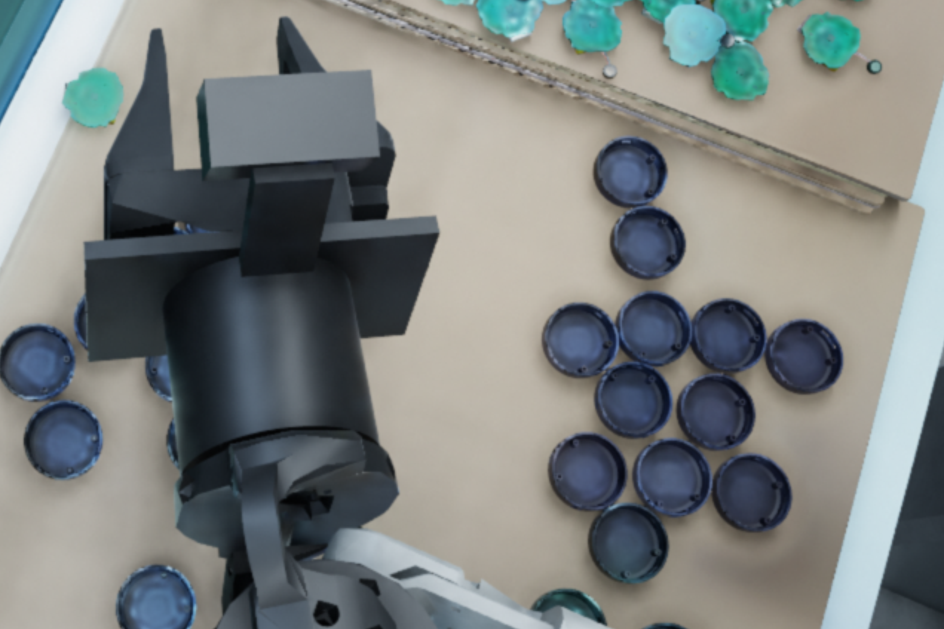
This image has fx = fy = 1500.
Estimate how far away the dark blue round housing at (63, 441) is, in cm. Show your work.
Real span ≈ 3.0 cm
Edges: (63, 400), (63, 480)
Span in pixels = 480 - 400 = 80 px
Depth = focal length * real span / span in pixels = 1500 * 3.0 / 80 = 56.2 cm
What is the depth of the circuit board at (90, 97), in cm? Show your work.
Real span ≈ 2.5 cm
Edges: (62, 97), (123, 97)
Span in pixels = 123 - 62 = 61 px
Depth = focal length * real span / span in pixels = 1500 * 2.5 / 61 = 61.5 cm
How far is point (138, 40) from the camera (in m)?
0.64
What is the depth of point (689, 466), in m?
0.59
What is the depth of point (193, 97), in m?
0.63
